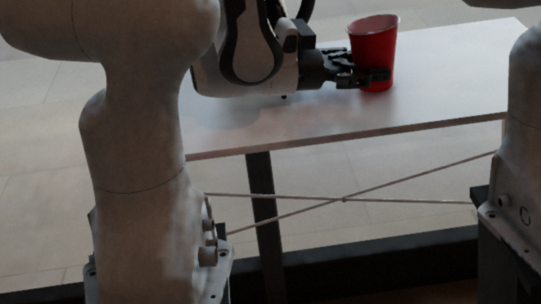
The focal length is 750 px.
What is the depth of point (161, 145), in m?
0.814
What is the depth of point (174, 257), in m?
0.811
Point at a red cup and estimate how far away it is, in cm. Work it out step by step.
Pixel: (376, 49)
Edge pixels: (372, 15), (372, 92)
Apparent size = 92 - 15 = 77 px
Real size: about 13.9 cm
Depth = focal length * real size / apparent size = 750 * 13.9 / 77 = 135.4 cm
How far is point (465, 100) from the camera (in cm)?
125.6
